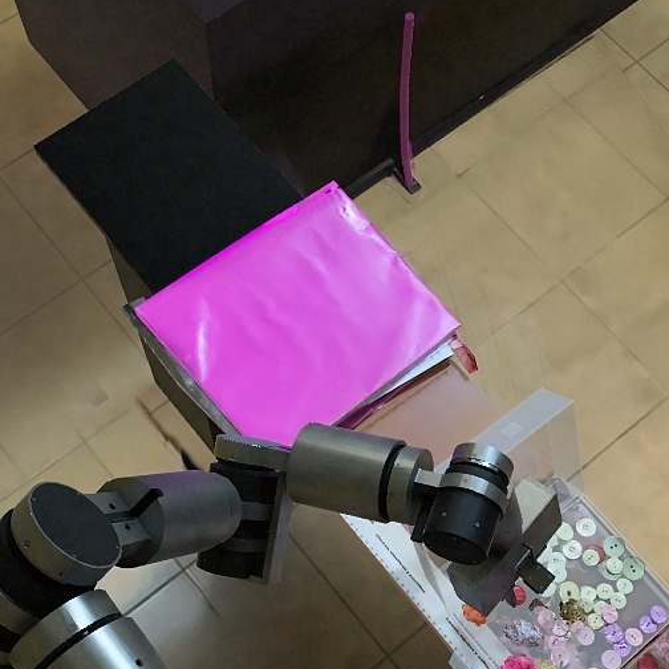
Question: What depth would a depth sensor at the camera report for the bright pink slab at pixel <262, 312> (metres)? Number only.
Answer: 1.43

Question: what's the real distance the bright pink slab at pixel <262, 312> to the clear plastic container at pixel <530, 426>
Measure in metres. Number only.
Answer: 0.39

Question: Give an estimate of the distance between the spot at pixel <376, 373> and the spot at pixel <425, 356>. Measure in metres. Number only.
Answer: 0.08

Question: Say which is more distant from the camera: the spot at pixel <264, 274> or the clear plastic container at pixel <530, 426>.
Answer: spot at pixel <264, 274>

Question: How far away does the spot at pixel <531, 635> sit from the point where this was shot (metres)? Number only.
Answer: 1.32

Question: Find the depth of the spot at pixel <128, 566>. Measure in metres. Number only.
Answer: 0.98

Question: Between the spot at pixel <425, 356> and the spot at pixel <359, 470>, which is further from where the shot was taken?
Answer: spot at pixel <425, 356>

